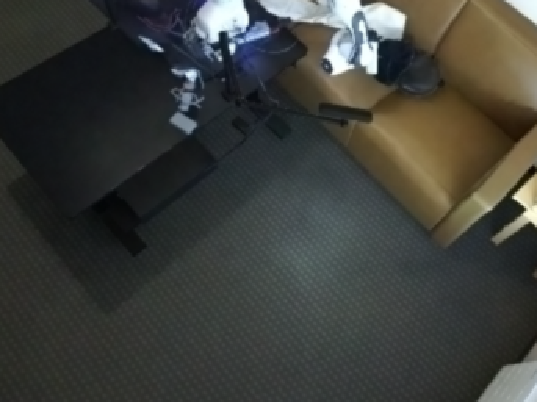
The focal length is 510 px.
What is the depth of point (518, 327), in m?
2.43
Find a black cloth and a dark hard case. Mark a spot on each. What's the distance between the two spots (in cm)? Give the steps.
Black cloth: at (392, 60), depth ≈ 235.6 cm
Dark hard case: at (421, 68), depth ≈ 242.1 cm
Difference across the image ≈ 15.0 cm
Depth difference = 242.1 − 235.6 = 6.5 cm
Total distance = √(difference across the image² + depth difference²) = √(15.0² + 6.5²) = 16.3 cm
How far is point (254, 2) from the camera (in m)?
2.19
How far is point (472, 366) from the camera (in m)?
2.33
